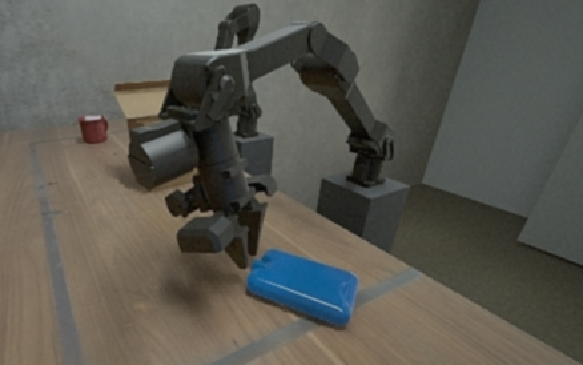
What's the camera depth reading for the blue plastic ice pack at pixel [325, 299]? (Unit: millimeters)
Answer: Approximately 389 millimetres.
Which one is farther, camera-wise: the point at [107, 33] or the point at [246, 53]?
Answer: The point at [107, 33] is further.
distance camera the point at [254, 129]
(Unit: millimeters)
Answer: 1150 millimetres, roughly.
